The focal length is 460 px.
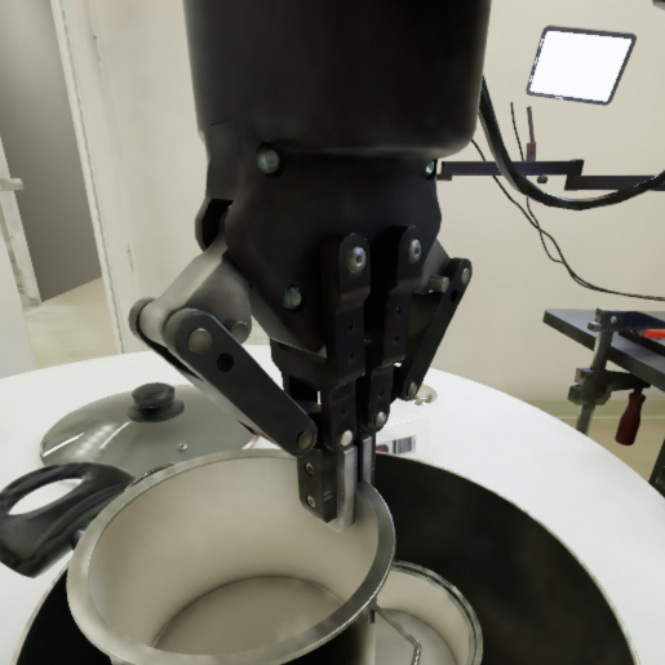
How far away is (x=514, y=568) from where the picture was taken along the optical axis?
0.800 feet

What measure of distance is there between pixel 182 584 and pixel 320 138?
17.6 centimetres

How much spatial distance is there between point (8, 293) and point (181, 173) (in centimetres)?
94.4

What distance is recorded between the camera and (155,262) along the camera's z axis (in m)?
1.941

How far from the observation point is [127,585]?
0.493 feet

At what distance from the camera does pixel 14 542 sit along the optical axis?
0.682 ft

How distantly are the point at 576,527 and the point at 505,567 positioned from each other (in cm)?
17.4

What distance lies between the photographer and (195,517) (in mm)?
179

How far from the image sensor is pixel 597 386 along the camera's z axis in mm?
592

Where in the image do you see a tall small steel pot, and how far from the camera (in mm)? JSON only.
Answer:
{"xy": [207, 579], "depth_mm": 188}

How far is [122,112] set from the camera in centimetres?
180.9

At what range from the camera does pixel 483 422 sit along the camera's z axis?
1.890 feet

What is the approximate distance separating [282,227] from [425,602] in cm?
26.5

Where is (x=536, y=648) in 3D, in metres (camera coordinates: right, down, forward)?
(0.113, 0.178, 0.224)

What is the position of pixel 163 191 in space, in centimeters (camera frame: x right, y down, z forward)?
(-64.1, -48.4, 187.8)
